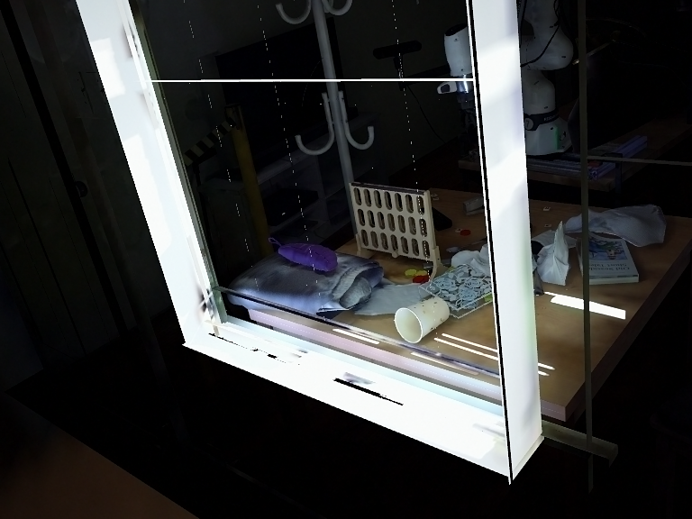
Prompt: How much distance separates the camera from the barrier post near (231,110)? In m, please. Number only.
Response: 2.90

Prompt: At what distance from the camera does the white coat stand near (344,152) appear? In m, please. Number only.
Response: 2.44

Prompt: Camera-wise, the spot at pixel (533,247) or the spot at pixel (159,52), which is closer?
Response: spot at pixel (533,247)

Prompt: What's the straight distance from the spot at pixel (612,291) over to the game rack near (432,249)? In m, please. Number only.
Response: 0.45

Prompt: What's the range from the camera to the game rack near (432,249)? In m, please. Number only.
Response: 1.78

